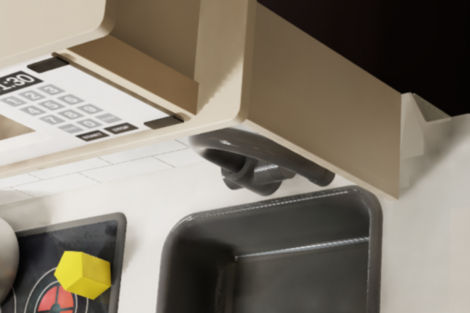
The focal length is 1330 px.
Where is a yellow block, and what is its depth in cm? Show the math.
Location: (96, 271)
Endpoints: (58, 265), (110, 284)
Span in the image = sqrt((110 - 58)**2 + (284 - 265)**2) = 55 px
True span ~ 5.4 cm
Distance from the camera = focal length * true span / span in the image = 1330 * 5.4 / 55 = 130.6 cm
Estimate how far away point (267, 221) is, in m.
1.205
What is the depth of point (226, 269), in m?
1.272
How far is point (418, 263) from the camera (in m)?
1.064
